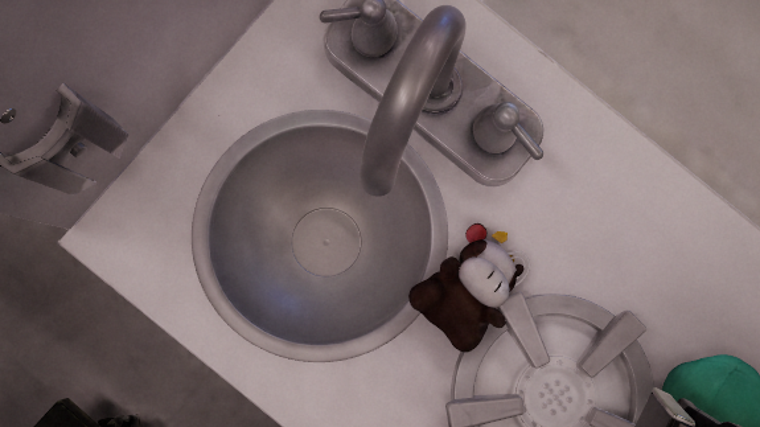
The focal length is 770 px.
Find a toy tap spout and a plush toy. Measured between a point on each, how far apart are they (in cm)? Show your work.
Toy tap spout: pixel (409, 95), depth ≈ 35.1 cm
Plush toy: pixel (455, 312), depth ≈ 47.7 cm
Offset across the image ≈ 11.3 cm
Depth offset = 47.7 - 35.1 = 12.6 cm
Straight-line distance = √(offset across the image² + depth offset²) = √(11.3² + 12.6²) = 16.9 cm
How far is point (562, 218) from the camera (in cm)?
51.5
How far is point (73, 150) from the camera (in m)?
0.413
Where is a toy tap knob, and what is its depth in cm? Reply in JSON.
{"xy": [498, 123], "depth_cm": 45.2}
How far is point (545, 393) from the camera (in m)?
0.491
